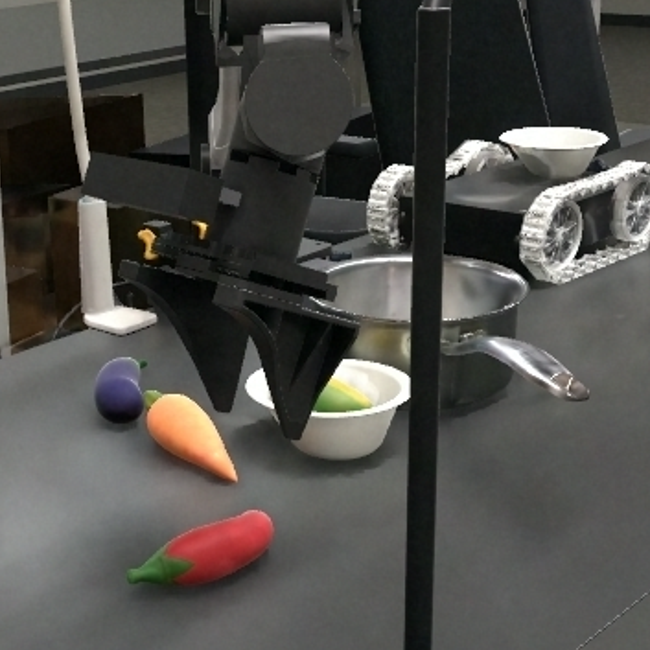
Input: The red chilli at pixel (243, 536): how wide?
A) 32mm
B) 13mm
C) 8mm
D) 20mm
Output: A
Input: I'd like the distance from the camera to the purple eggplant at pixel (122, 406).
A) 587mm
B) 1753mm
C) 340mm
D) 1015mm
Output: D
